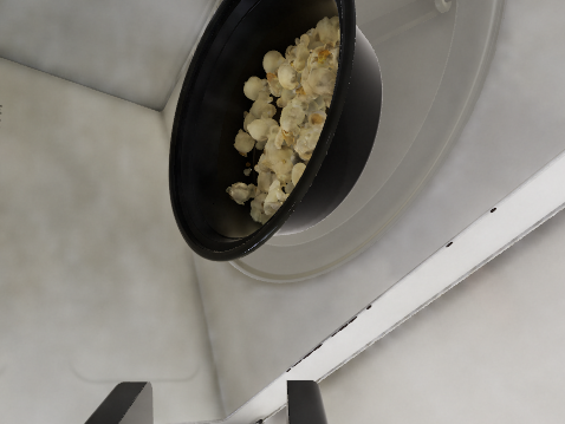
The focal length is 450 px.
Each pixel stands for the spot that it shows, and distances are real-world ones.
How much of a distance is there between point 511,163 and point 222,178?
20.3cm

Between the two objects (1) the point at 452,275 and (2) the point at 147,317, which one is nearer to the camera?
(1) the point at 452,275

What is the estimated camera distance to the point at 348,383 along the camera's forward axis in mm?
297

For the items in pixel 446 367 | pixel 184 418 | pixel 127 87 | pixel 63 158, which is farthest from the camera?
pixel 127 87

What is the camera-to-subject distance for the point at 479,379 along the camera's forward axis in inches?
9.04

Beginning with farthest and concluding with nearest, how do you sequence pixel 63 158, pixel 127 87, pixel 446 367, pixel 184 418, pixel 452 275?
pixel 127 87
pixel 63 158
pixel 184 418
pixel 446 367
pixel 452 275

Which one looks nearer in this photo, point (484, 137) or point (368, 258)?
point (484, 137)

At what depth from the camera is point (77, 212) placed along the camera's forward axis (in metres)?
0.349

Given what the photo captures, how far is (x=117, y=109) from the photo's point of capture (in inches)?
18.34

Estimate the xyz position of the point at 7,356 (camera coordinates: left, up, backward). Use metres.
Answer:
(0.156, -0.082, -0.252)

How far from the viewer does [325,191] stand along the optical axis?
236mm

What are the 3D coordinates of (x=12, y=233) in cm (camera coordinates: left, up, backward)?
(18.3, -1.5, -30.4)

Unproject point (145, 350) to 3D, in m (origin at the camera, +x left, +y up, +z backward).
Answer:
(0.094, -0.095, -0.305)

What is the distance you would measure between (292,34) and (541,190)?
195mm

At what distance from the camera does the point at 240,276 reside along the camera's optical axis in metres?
0.322

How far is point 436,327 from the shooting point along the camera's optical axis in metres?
0.255

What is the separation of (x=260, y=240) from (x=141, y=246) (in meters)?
0.176

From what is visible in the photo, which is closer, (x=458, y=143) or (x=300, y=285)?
(x=458, y=143)

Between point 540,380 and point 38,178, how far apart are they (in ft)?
1.160

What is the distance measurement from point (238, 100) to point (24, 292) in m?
0.196

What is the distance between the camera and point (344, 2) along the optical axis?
206 millimetres

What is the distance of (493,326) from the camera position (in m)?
0.230

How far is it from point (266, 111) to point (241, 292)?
127mm
